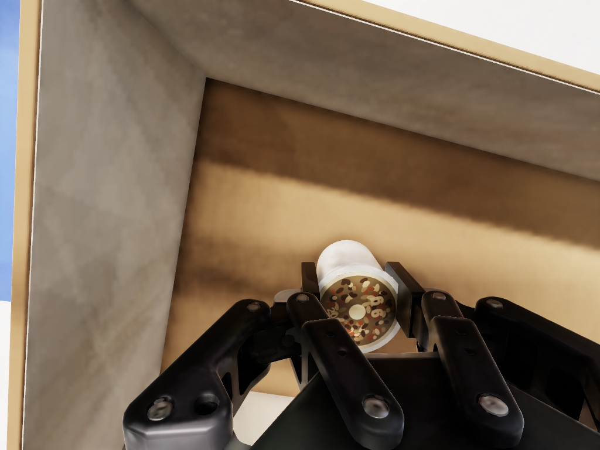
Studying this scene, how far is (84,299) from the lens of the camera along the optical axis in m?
0.09

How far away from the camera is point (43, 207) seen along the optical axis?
6.5cm

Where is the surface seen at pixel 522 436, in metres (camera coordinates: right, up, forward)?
(0.047, -0.045, 0.067)

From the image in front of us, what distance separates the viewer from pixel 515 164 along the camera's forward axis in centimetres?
18.8

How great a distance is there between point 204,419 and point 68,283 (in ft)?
0.16

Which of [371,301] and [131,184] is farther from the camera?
[371,301]

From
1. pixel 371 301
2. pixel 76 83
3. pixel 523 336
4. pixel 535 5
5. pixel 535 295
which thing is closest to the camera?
pixel 76 83

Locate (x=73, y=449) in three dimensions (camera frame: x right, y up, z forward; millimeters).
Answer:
(-75, -74, 104)

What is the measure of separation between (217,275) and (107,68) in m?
0.13

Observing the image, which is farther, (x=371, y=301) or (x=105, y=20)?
(x=371, y=301)

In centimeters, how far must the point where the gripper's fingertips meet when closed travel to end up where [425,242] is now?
6.1

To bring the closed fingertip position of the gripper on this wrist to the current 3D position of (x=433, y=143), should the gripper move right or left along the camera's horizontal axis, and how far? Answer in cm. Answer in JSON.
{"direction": "right", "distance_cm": 5.1}

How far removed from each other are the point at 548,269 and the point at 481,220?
6.1 cm

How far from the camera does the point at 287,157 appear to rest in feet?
0.58

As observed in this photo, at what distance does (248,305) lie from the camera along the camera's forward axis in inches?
4.51

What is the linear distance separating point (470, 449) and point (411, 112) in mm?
112

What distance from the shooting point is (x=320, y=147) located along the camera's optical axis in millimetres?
178

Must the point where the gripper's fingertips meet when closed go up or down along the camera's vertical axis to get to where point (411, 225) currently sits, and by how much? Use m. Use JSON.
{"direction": "up", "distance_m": 0.028}

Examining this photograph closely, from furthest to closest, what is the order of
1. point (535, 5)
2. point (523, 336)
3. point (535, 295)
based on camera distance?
point (535, 295)
point (535, 5)
point (523, 336)

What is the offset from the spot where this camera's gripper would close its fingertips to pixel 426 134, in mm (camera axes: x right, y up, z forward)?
(45, 80, 8)

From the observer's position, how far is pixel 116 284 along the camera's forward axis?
0.11m

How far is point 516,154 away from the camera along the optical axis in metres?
0.17

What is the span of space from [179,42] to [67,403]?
0.389ft

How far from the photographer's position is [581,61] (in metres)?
0.18

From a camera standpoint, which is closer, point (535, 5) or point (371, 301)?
point (371, 301)

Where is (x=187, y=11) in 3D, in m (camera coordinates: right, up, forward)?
(-0.027, 0.051, 0.075)

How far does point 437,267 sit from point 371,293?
7.8 cm
